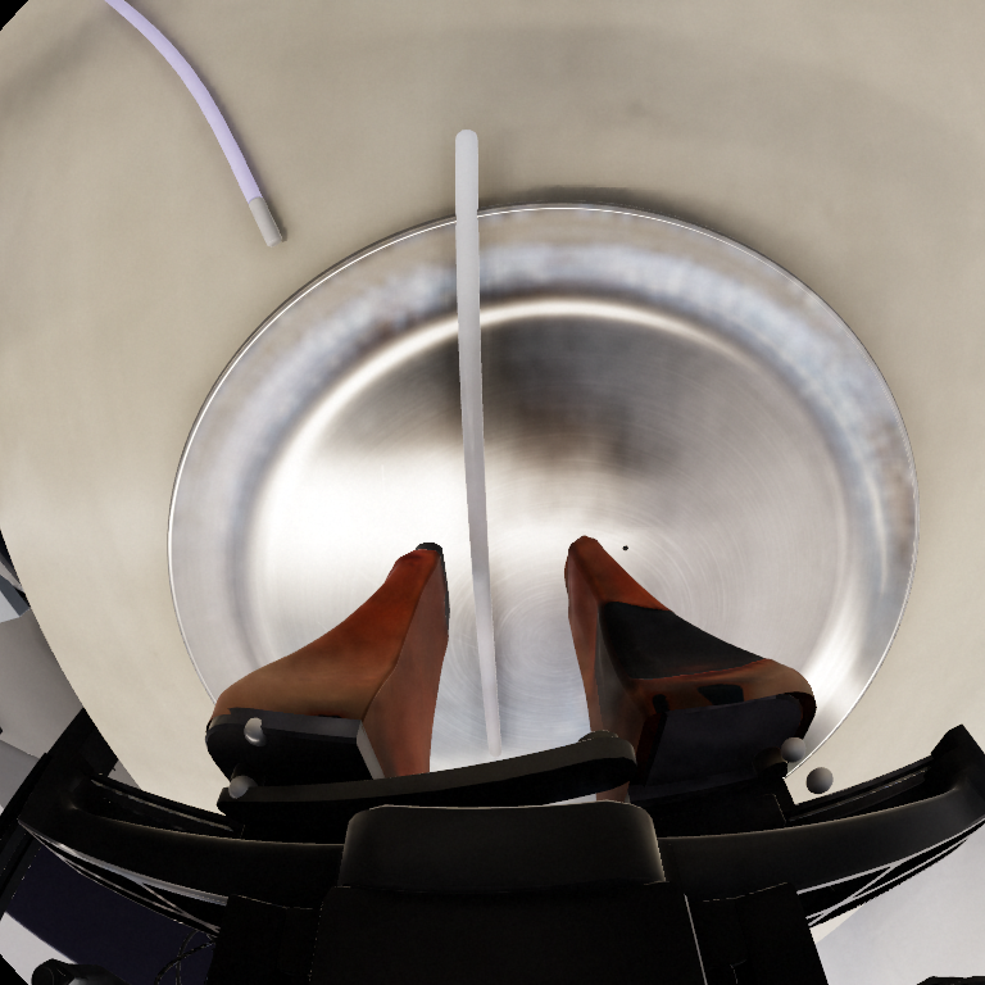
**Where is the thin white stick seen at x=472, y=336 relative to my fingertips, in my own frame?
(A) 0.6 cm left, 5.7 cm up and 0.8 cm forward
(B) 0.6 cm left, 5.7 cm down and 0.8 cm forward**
(A)

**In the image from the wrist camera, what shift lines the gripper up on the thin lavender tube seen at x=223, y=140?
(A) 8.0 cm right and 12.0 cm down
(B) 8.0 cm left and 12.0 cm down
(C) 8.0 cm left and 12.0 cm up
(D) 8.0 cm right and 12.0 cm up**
(C)

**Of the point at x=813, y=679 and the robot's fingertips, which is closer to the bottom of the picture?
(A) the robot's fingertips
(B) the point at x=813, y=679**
(B)

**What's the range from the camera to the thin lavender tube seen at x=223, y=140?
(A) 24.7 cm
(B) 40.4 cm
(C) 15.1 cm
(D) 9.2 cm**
(D)

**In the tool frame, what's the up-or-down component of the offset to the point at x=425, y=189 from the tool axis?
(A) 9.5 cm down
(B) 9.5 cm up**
(B)

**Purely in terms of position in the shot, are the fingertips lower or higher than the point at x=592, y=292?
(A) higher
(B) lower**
(B)

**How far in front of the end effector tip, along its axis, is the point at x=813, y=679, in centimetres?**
1.1 cm

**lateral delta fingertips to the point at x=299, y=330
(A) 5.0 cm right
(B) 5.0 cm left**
(B)

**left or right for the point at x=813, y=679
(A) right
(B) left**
(A)

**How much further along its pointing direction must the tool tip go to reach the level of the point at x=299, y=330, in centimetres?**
1.4 cm

